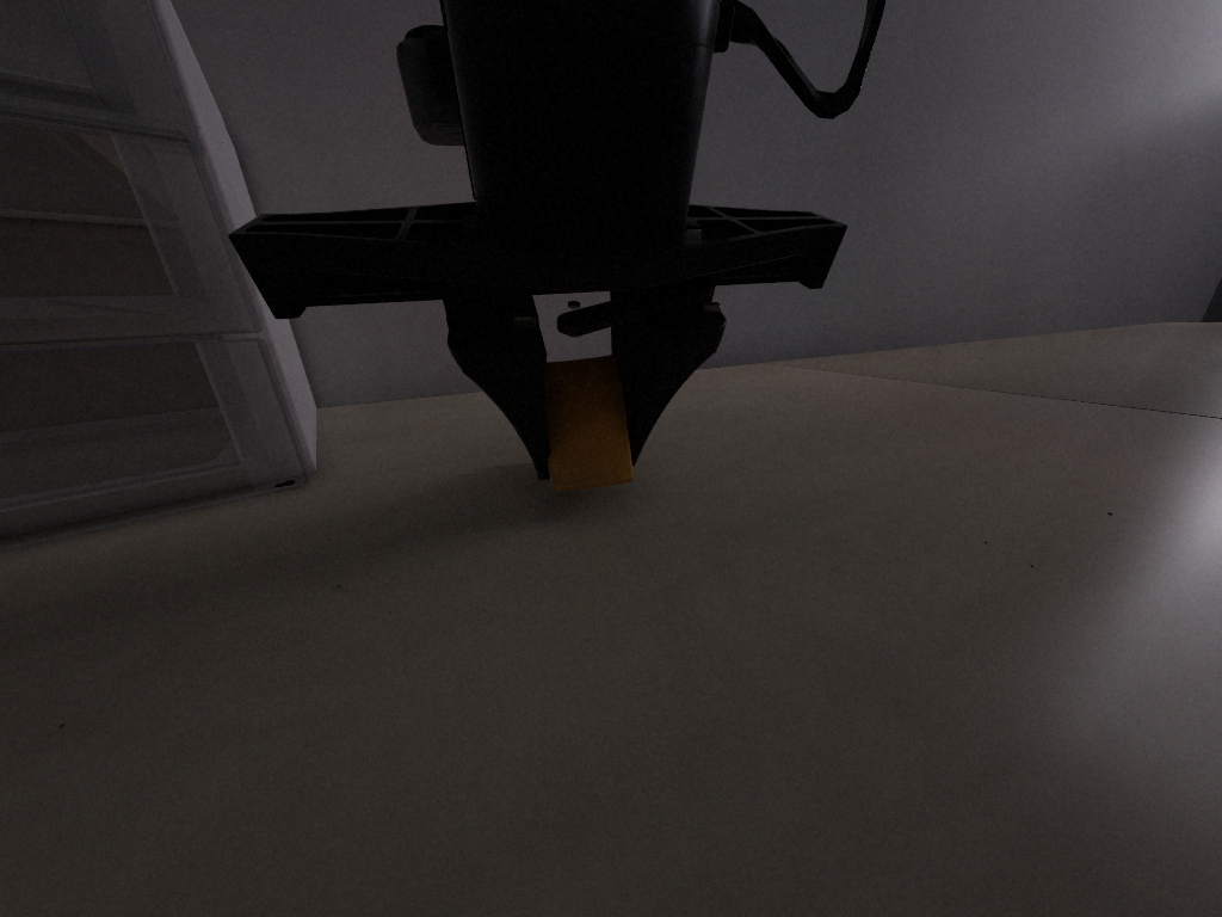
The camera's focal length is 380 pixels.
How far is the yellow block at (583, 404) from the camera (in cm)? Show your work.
Real size ≈ 5.0 cm
Endpoints: (578, 359), (592, 486)
Size in the image = sqrt((592 - 578)^2 + (486 - 359)^2) = 128 px
Distance from the camera = focal length * real size / size in the image = 380 * 5.0 / 128 = 14.8 cm
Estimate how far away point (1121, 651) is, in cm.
8.3
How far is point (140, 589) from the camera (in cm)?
11.9
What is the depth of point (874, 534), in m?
0.130
